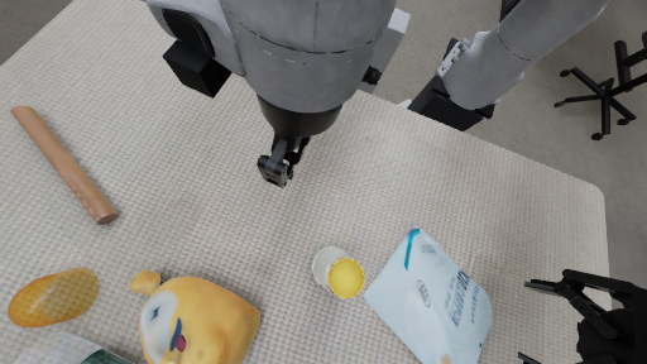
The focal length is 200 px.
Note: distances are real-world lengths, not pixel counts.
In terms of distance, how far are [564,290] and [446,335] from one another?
0.194 m

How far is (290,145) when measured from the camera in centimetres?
18.9

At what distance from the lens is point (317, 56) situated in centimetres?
8.9

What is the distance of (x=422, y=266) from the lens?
0.396 meters

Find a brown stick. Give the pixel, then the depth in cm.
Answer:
[23, 115], 35.1 cm

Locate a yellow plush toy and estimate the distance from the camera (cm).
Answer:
[201,327], 24.9 cm

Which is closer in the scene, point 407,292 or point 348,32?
point 348,32

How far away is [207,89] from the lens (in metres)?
0.142

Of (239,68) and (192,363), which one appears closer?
(239,68)

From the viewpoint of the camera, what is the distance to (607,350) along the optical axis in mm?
202

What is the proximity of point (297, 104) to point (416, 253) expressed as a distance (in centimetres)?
39.5

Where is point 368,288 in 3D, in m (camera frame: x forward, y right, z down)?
(0.379, 0.085, 0.201)

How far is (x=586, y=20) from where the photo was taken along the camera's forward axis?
0.325m

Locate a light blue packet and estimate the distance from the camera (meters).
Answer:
(440, 321), 0.364 meters

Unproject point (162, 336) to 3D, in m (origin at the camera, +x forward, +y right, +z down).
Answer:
(0.241, -0.193, 0.186)

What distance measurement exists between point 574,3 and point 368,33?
1.540ft

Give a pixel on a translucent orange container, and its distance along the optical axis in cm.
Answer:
(52, 298), 27.4 cm

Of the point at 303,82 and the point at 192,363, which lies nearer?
the point at 303,82

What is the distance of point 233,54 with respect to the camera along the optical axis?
4.23 inches

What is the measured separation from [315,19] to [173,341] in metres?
0.347

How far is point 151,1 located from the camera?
10.9 cm
